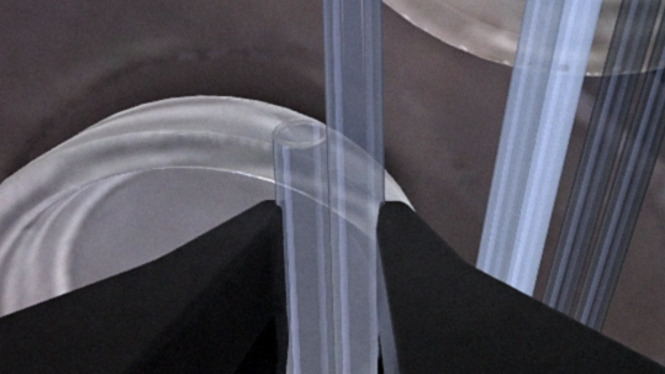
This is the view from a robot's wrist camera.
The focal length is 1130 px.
Only counting the approach direction, the translucent straw at pixel (499, 248) is forward of the fingertip plane by 6.6 centimeters.
In the photo, the translucent straw at pixel (499, 248) is found to the right of the gripper.
